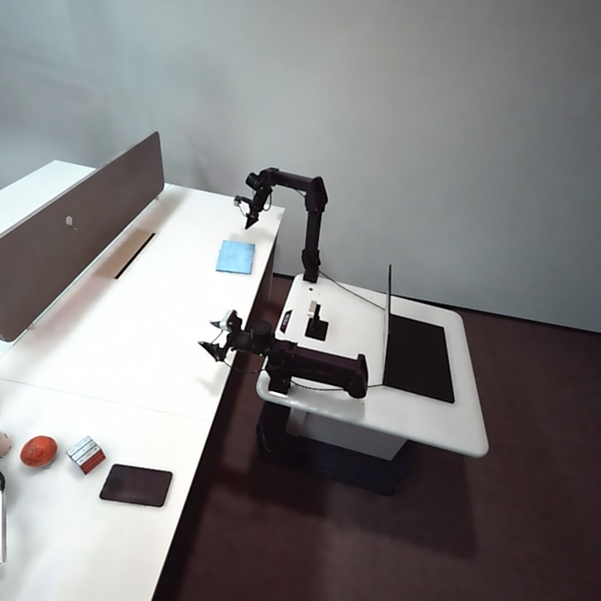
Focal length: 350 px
How much farther pixel [177, 357] is than the black phone at [136, 480] from the camera: 0.30 m.
From where the picture was taken, the puzzle cube at [91, 458] is about 0.88 m away.
The red orange fruit at [40, 450] lies at roughly 0.86 m from the camera.
Measured from the camera, pixel [173, 185] is 2.08 m away.
The laptop at [403, 352] lies at roughly 1.35 m from the camera.
The camera sees pixel [163, 244] at a depth of 1.65 m.
